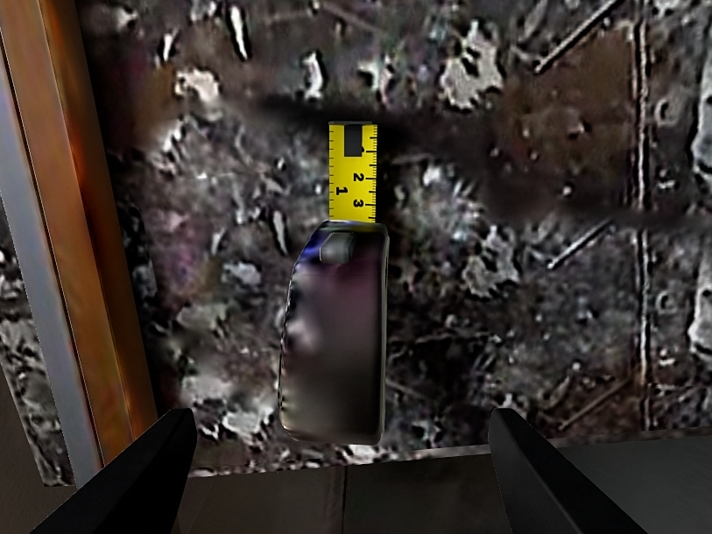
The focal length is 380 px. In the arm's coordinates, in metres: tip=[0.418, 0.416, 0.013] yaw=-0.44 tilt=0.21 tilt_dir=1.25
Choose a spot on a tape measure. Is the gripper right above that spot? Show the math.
Tape measure: pixel (313, 370)
Going straight down, the gripper lands at: (345, 376)
Gap right in the image ≈ -0.009 m
Gap up in the image ≈ 0.001 m
Image right, in the arm's axes = (cos(yaw), sin(yaw)) = (cos(-0.44), sin(-0.44)) = (0.905, -0.426)
Image up, in the arm's axes = (-sin(yaw), cos(yaw)) = (0.426, 0.905)
Move = gap right × image right + gap up × image up = -0.009 × (0.905, -0.426) + 0.001 × (0.426, 0.905) = (-0.008, 0.005) m
Target = tip + move = (0.418, 0.416) + (-0.008, 0.005) = (0.410, 0.421) m
Distance to move = √((-0.008)² + 0.005²) = 0.009 m
Lined up (within 0.02 m)? 0.009 < 0.02, so yes
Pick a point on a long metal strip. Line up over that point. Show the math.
Long metal strip: pixel (12, 14)
Going straight down, the gripper lands at: (345, 376)
Gap right in the image ≈ -0.114 m
Gap up in the image ≈ 0.108 m
Image right, in the arm's axes = (cos(yaw), sin(yaw)) = (cos(-0.44), sin(-0.44)) = (0.905, -0.426)
Image up, in the arm's axes = (-sin(yaw), cos(yaw)) = (0.426, 0.905)
Move = gap right × image right + gap up × image up = -0.114 × (0.905, -0.426) + 0.108 × (0.426, 0.905) = (-0.057, 0.146) m
Target = tip + move = (0.418, 0.416) + (-0.057, 0.146) = (0.361, 0.562) m
Distance to move = √((-0.057)² + 0.146²) = 0.157 m
Lined up already (within 0.02 m)? 0.157 ≥ 0.02, so no
